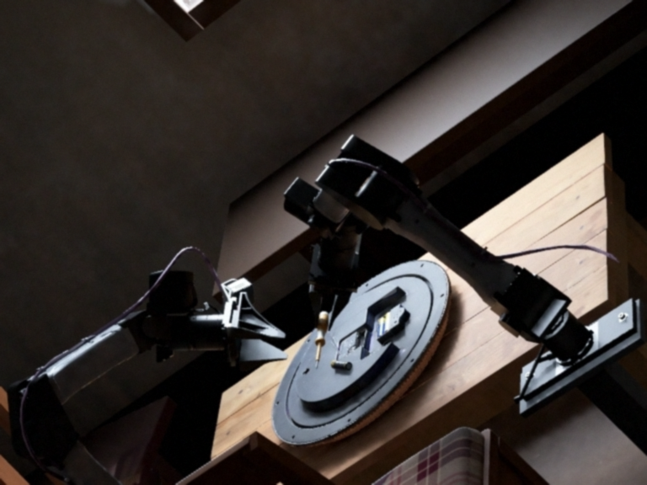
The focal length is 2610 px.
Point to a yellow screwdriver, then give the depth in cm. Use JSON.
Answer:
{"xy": [322, 332], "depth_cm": 421.6}

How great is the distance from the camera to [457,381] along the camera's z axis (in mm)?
4107

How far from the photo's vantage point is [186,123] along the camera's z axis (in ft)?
16.32

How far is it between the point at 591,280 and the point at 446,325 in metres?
0.33

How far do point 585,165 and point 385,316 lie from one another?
1.359ft

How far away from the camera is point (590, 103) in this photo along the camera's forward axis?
487.7cm

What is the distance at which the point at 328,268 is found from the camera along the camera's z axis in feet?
13.72

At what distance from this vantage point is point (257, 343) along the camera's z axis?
13.906 ft

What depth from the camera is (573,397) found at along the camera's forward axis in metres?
4.75

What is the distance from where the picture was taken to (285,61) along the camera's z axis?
487.9cm

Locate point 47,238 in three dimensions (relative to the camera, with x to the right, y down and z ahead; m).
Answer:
(-0.544, -0.007, 5.152)

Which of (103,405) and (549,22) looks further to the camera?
(103,405)

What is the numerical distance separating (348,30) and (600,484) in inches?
38.48

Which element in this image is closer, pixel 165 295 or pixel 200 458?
pixel 165 295

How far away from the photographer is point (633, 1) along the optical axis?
4395 millimetres

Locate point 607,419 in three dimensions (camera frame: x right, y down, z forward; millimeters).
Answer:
(502, 313, 4613)

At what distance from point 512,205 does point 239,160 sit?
2.596 ft

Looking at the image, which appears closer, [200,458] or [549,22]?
[549,22]
